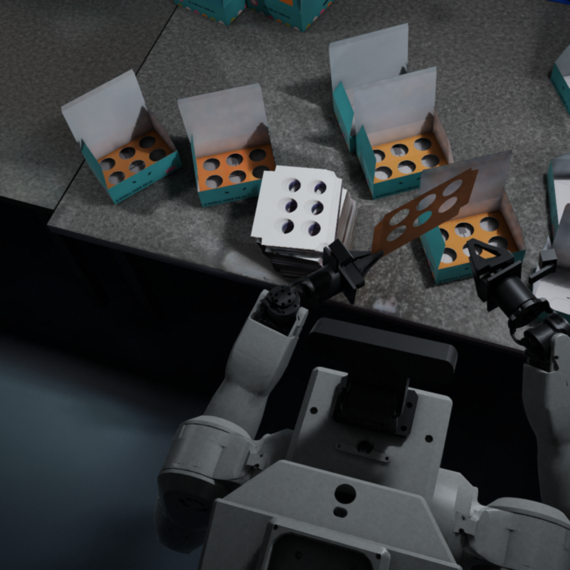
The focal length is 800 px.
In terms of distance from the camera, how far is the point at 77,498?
2.262 m

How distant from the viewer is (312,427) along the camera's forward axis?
3.308 feet

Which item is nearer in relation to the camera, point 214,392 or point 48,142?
point 48,142

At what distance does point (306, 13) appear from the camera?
7.136ft

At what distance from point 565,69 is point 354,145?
570 mm

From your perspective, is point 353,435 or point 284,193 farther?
point 284,193

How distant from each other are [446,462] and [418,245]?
70.4cm

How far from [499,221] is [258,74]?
77.5cm

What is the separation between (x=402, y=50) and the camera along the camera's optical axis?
193.9cm

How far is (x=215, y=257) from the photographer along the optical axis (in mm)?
1866

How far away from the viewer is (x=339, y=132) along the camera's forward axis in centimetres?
201.7

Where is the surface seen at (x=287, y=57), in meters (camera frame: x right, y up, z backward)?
(0.007, 0.614, -2.168)

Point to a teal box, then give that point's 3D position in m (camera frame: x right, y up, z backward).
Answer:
(120,123), at (-0.409, 0.402, -1.996)

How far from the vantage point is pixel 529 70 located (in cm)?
205.3

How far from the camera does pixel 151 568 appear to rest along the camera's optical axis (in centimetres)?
214.4

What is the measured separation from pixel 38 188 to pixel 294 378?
90.5 centimetres

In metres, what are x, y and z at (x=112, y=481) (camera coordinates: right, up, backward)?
(-0.490, -0.557, -2.277)

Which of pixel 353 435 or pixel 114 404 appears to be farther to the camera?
pixel 114 404

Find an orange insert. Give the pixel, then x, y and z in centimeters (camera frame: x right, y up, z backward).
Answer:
(141, 153), at (-36.3, 33.2, -202.2)
